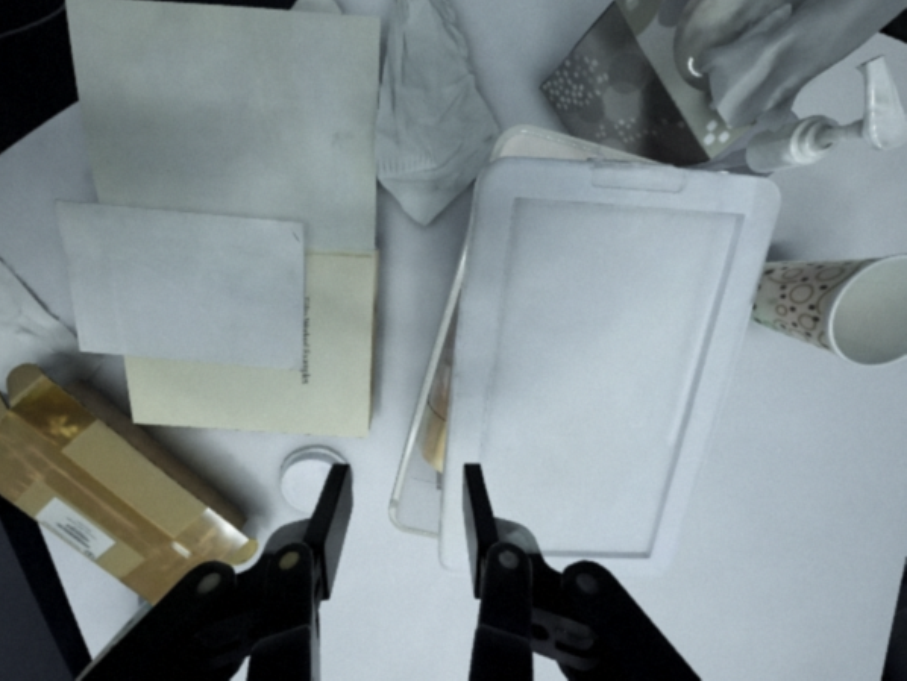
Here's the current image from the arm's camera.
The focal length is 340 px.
To center on the brown cardboard box located at column 129, row 534, the arm must translate left.
The tissue located at column 783, row 35 lies roughly 11.1 inches from the fingertips.
I need to move sideways to line up with the white paper sheet located at column 126, row 269, and the move is 10.3 inches to the left.
The separation between the fingertips and the crumpled white tissue located at column 437, row 147 measures 10.4 inches.
The gripper's remaining advance to be level with the point at column 378, row 596 is 8.9 inches.
To line the gripper up with the point at column 564, row 105, it needs to move 5.3 inches to the right.
The point at column 378, row 596 is positioned to the gripper's left.
Only counting the approach direction, the point at column 564, row 105 is forward of the fingertip plane by 8.9 inches.
